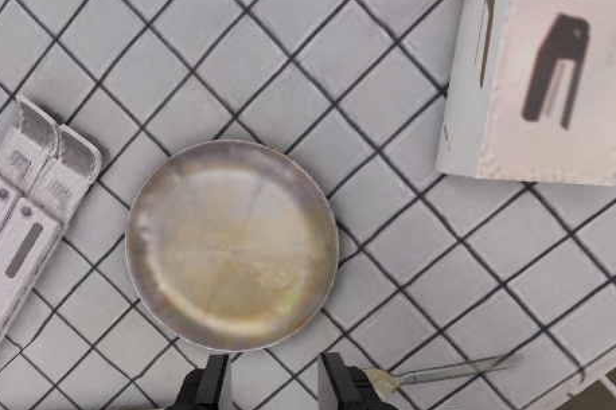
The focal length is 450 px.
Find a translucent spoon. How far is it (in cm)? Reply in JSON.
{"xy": [451, 371], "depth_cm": 29.8}
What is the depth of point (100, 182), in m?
0.31
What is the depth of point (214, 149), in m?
0.28
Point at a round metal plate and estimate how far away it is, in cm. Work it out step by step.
Position in the image: (254, 268)
Opposite edges: (232, 138), (232, 352)
Apparent size = 352 - 138 = 214 px
Real size: about 14.1 cm
Depth = focal length * real size / apparent size = 450 * 14.1 / 214 = 29.6 cm
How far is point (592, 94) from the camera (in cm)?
20.5
